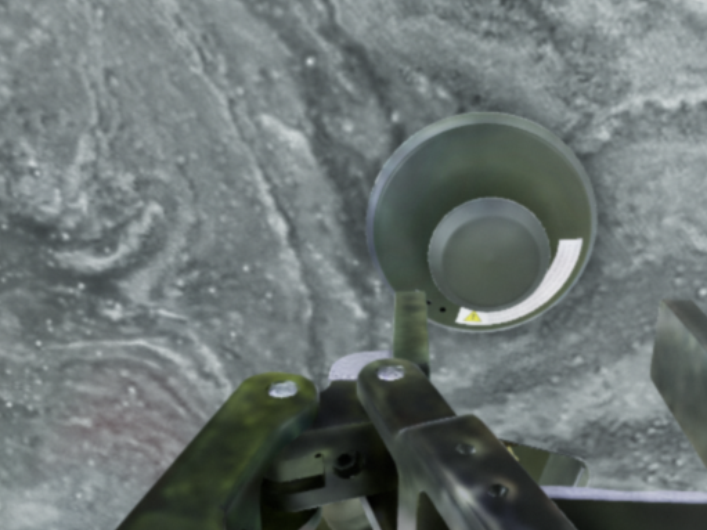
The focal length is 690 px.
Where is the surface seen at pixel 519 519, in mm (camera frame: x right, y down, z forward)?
(19, 30, 81)

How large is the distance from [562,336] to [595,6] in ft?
0.40

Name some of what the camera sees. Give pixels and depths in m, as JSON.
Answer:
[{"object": "black round lid", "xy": [497, 258], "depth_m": 0.213}]

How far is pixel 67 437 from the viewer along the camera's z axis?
305 millimetres

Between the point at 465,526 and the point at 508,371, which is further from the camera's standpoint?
the point at 508,371

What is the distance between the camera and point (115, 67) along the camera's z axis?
0.811ft

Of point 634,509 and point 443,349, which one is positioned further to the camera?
point 443,349

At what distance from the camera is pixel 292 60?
0.24m

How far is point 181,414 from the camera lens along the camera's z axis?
0.30 meters

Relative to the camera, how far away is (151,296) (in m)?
0.28

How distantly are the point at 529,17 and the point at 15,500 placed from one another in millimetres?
295

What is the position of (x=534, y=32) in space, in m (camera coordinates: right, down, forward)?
(0.061, -0.078, 0.231)

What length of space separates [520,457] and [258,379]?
1.737 feet

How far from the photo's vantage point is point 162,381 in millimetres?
291

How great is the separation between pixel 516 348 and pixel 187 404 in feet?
0.45

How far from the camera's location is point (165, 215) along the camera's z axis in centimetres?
26.5

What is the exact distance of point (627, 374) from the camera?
10.75 inches

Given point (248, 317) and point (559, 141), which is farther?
point (248, 317)
